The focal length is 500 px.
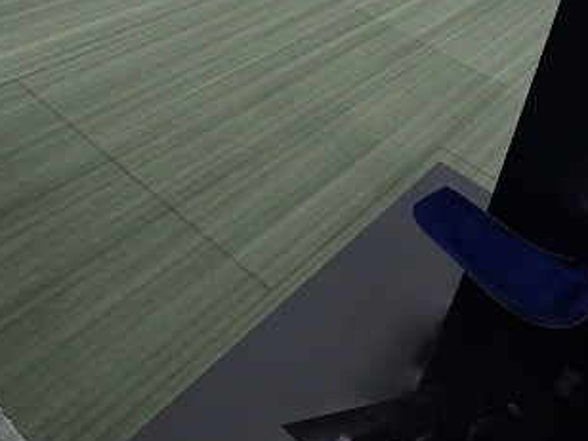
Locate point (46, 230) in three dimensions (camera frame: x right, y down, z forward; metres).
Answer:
(-0.249, 0.007, 0.617)

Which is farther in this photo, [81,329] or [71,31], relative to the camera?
[71,31]

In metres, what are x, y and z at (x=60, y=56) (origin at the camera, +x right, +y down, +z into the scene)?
(-0.325, -0.243, 0.822)

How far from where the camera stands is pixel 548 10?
896 millimetres

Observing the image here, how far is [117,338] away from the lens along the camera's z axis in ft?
1.74

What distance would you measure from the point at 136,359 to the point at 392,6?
73.1cm

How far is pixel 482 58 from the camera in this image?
31.37 inches

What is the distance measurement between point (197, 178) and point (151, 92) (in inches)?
7.34

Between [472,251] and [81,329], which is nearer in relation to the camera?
[472,251]

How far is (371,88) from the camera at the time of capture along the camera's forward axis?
29.64 inches

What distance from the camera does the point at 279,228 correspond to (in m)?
0.60

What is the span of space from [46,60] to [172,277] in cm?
44.4

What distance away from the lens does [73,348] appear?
0.53m

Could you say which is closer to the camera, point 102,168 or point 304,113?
point 102,168

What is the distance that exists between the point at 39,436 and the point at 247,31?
628 millimetres

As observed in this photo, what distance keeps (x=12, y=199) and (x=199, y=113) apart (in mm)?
229

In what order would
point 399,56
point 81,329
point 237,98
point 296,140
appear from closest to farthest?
point 81,329
point 296,140
point 237,98
point 399,56

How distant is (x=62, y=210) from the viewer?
0.63 meters

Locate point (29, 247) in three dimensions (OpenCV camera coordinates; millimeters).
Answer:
(-259, 24, 604)

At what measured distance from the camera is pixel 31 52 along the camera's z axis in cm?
83.0

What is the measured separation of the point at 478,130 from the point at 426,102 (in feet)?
0.31

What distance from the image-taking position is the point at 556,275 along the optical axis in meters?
0.21

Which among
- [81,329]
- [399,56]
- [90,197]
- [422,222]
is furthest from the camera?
[399,56]
